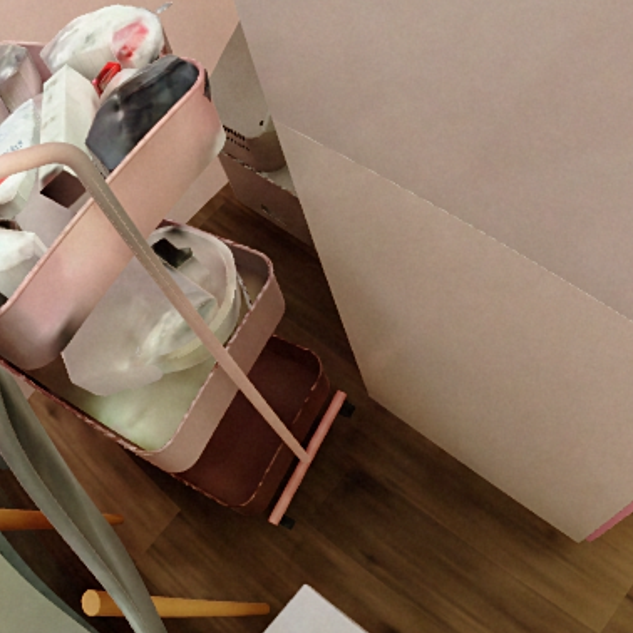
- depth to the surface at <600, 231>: 0.380 metres.
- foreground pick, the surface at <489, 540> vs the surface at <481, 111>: The surface at <481, 111>.
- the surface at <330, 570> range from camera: 1.089 metres.
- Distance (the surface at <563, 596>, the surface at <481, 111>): 0.929 metres.
